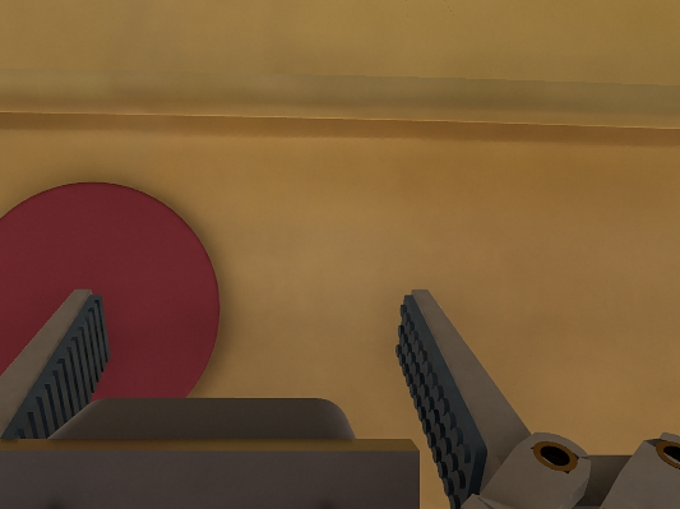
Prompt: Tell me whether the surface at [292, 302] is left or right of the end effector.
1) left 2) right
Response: 2) right

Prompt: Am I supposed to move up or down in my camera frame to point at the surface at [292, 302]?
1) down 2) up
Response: 1) down

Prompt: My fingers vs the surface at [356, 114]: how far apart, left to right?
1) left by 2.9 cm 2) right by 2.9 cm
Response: 2) right by 2.9 cm

